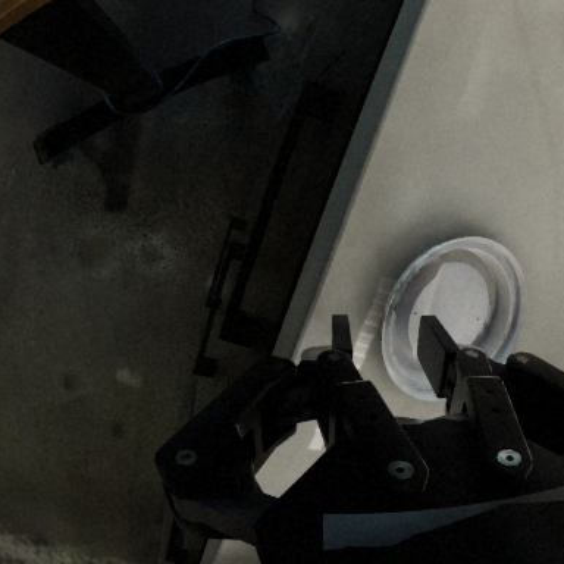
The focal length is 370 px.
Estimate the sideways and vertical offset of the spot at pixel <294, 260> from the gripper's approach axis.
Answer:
The in-plane displacement from the gripper axis to the spot at pixel <294, 260> amounts to 4.6 cm to the left and 1.5 cm up.
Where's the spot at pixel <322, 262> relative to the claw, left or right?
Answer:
left
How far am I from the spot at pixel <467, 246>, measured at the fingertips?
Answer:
Distance is 6.3 cm.
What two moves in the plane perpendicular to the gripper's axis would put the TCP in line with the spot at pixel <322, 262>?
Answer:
Shift 2.8 cm to the left and 2.8 cm up.
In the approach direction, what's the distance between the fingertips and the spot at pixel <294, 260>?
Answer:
Close to 7.8 cm.
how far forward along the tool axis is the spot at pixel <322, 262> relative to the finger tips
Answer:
2.4 cm from the fingertips.
